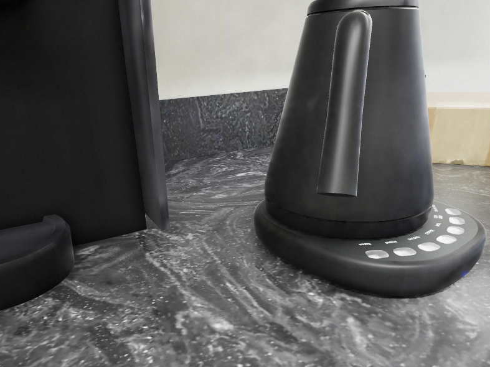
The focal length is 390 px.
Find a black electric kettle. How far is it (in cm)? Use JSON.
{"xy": [338, 127], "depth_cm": 22.3}
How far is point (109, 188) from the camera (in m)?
0.375
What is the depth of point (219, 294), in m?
0.292
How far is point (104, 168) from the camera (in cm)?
36.6
